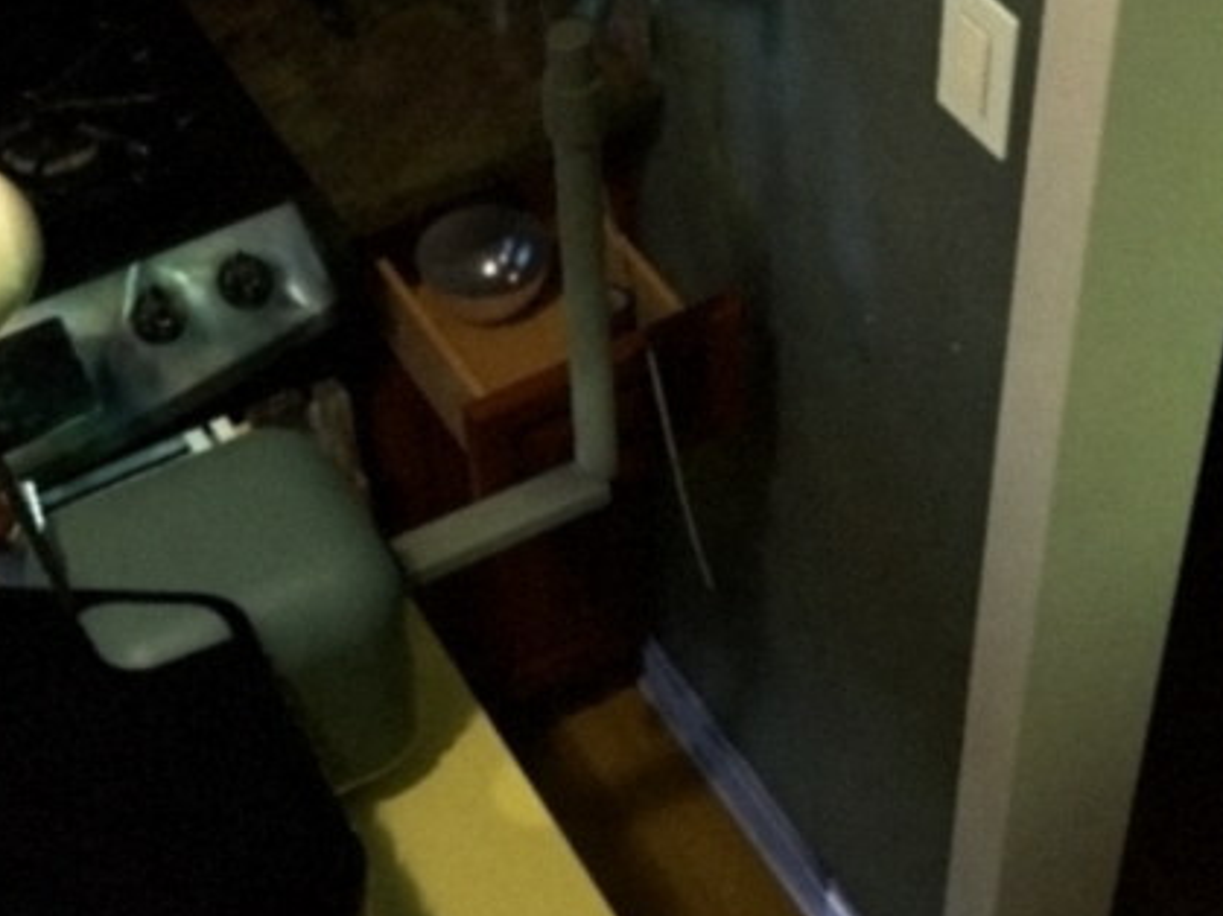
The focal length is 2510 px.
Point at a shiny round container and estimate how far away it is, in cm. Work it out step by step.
Pixel: (488, 243)
Edge pixels: (414, 262), (548, 262)
Size in pixels = 548 - 414 = 134 px
Physical size ≈ 11.9 cm
Depth = focal length × physical size / size in pixels = 2510 × 11.9 / 134 = 222.9 cm
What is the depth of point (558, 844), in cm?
176.5
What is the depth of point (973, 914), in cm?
222.4
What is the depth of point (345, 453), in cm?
203.1
